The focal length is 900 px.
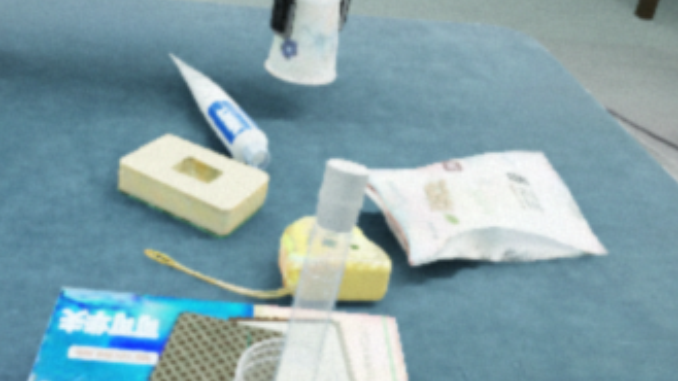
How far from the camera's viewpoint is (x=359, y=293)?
2.197 ft

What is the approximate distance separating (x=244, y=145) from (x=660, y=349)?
1.245 feet

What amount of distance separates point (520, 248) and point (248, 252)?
0.743 feet

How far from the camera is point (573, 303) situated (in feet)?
2.381

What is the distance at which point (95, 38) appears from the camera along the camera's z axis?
3.319 ft

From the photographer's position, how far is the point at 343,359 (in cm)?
54.3

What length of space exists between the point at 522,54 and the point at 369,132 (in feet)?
1.198

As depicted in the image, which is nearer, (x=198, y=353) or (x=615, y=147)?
(x=198, y=353)

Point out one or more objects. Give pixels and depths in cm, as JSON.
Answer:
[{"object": "white snack bag", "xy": [456, 211], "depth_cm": 74.3}, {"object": "white paper cup", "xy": [314, 33], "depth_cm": 86.7}]

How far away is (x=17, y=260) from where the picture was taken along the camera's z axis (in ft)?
2.132

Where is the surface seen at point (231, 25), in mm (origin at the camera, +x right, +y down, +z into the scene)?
(-134, -207, 1113)

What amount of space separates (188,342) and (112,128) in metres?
0.364

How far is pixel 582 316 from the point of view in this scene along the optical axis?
2.341 ft

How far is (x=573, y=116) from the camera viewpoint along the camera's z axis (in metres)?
1.046

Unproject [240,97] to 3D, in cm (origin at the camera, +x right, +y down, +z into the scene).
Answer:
(-10.4, -9.8, 94.1)

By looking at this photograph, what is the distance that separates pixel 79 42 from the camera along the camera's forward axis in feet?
3.262

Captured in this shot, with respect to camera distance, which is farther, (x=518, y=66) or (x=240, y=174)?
(x=518, y=66)

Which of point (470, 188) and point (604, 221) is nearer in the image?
point (470, 188)
